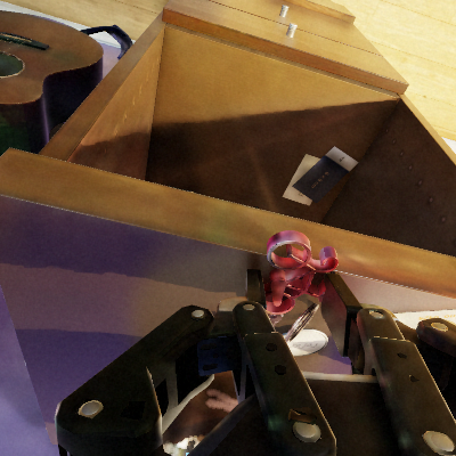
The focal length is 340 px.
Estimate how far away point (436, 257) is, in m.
0.190
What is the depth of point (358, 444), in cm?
7.0
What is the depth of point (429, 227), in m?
0.363
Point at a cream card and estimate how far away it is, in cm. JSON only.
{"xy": [310, 160], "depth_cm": 54.8}
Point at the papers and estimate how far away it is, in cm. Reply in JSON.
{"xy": [312, 185], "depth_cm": 57.8}
